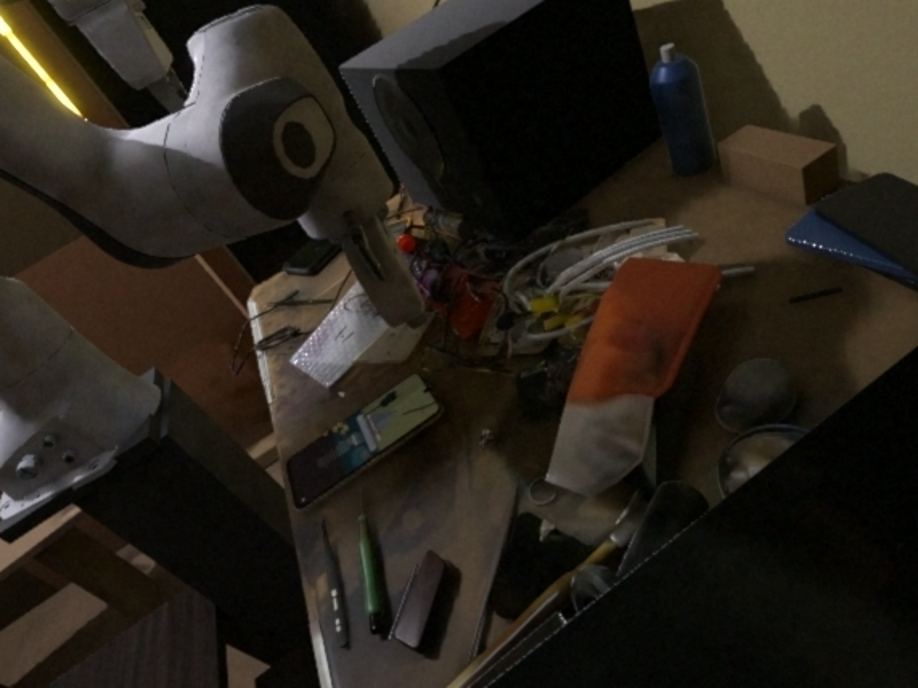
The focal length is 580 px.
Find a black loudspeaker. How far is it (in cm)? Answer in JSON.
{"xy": [487, 71], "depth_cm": 62.8}
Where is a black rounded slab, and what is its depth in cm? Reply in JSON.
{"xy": [917, 229], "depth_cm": 45.7}
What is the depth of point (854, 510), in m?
0.220
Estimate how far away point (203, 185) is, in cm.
36.4
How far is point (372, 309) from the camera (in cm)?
71.9
